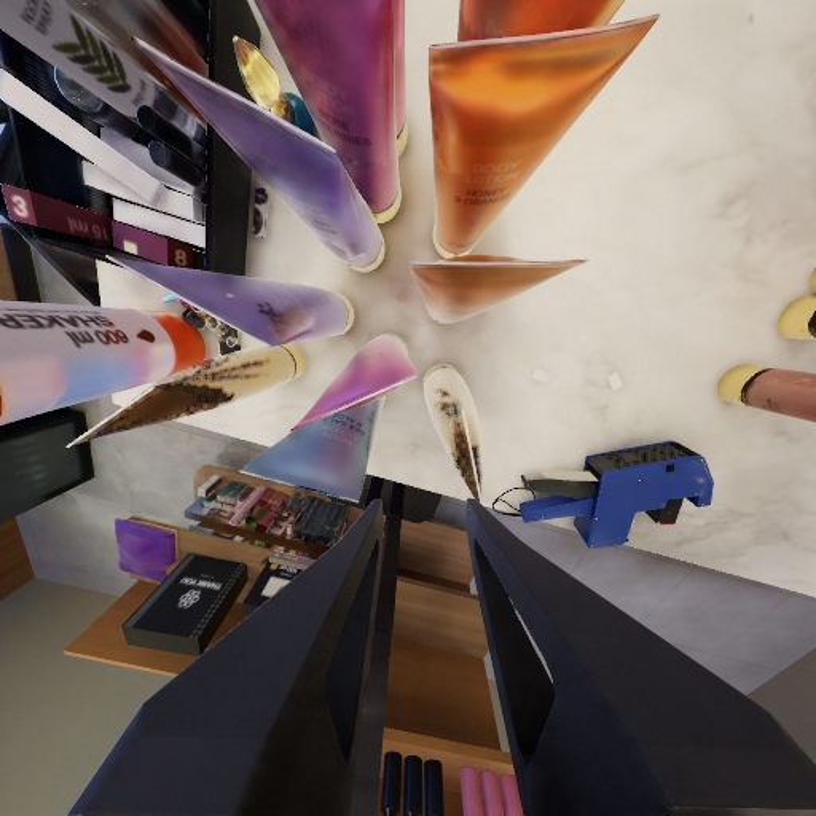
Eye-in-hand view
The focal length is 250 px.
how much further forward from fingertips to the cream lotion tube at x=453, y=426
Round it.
5 cm
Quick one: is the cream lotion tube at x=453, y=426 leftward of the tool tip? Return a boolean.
false
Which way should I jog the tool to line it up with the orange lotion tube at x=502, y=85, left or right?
right
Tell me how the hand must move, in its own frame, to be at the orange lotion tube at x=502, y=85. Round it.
3 cm right, 16 cm up and 5 cm forward
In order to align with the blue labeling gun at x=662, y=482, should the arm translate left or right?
right
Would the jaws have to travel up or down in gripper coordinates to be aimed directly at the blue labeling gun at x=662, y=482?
down
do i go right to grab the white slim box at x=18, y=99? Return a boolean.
false
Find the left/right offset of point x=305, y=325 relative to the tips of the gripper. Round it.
8 cm left
